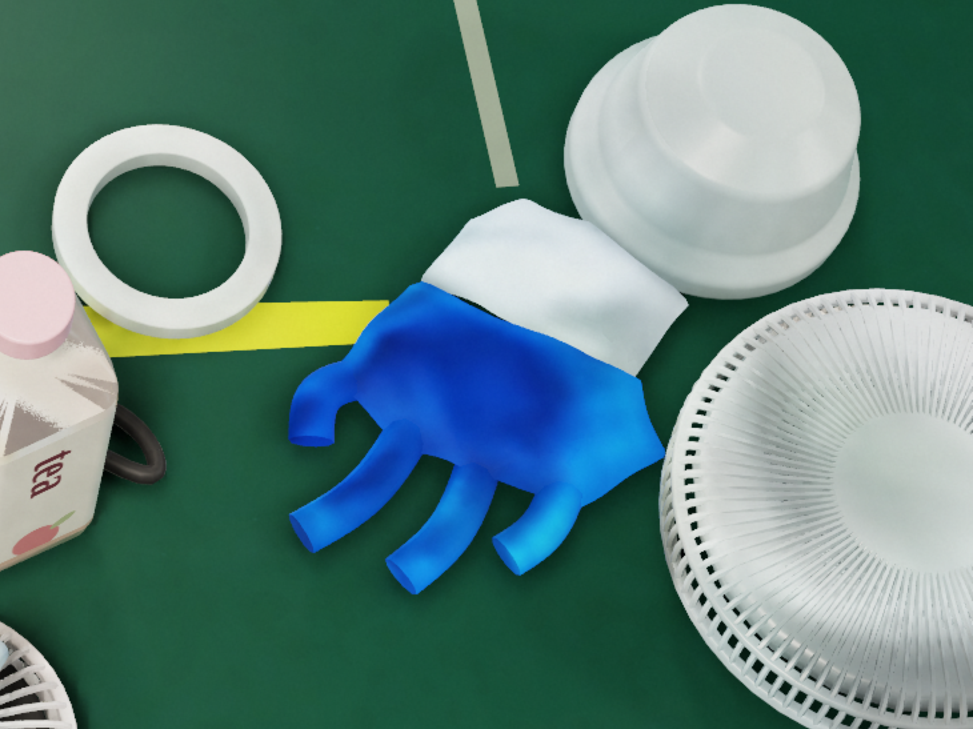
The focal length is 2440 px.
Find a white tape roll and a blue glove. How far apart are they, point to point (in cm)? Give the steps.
White tape roll: at (191, 317), depth ≈ 115.5 cm
Blue glove: at (505, 421), depth ≈ 115.7 cm
Difference in the image plane ≈ 15.7 cm
Depth difference = 115.7 - 115.5 = 0.2 cm
Distance = sqrt(difference in the image plane^2 + depth difference^2) = sqrt(15.7^2 + 0.2^2) = 15.7 cm
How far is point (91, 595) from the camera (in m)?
1.113
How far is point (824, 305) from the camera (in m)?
1.159
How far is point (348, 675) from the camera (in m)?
1.120
